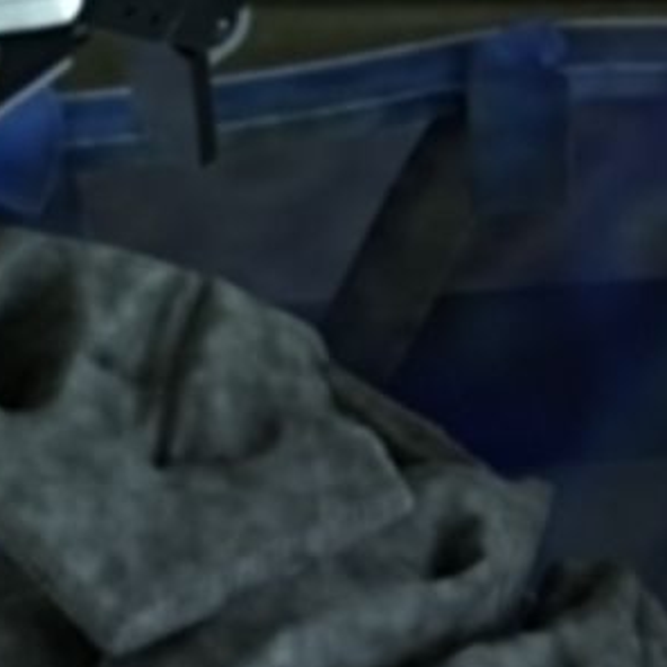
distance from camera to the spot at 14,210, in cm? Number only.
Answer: 122.6
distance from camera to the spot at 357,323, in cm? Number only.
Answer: 128.0
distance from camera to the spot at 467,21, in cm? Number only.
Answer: 204.9
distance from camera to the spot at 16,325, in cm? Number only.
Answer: 110.5
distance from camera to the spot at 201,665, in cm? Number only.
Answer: 106.9
